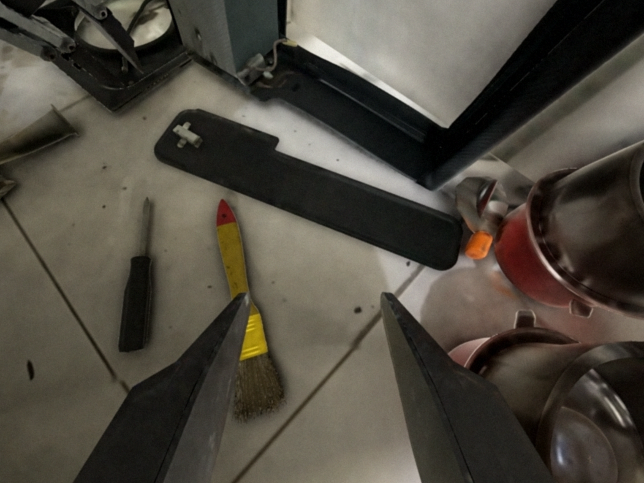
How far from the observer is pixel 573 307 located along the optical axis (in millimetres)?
208

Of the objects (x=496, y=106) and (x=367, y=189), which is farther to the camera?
(x=367, y=189)

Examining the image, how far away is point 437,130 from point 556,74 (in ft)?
0.448

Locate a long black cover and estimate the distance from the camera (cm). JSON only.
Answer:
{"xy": [274, 181], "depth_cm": 26.9}

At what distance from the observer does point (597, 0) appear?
15.1 cm

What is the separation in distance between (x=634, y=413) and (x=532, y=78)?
0.219m

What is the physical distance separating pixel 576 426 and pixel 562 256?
0.109 m

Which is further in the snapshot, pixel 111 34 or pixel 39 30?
pixel 111 34

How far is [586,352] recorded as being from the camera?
0.431 ft

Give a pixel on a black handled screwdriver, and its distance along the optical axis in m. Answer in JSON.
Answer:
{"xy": [140, 281], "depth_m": 0.225}

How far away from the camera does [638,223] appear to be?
0.158m

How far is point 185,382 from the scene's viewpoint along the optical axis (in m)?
0.049

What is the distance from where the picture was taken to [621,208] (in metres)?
0.164

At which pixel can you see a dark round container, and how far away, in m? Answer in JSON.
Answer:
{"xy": [619, 224], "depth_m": 0.166}

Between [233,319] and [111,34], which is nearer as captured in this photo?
[233,319]

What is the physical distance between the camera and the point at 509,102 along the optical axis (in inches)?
6.79

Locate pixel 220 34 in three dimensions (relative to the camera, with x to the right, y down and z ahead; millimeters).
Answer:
(-93, -192, 224)

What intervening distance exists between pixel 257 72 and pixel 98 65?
0.139 m

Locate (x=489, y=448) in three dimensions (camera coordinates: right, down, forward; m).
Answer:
(0.025, 0.031, 0.042)

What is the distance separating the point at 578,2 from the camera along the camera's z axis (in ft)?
0.511
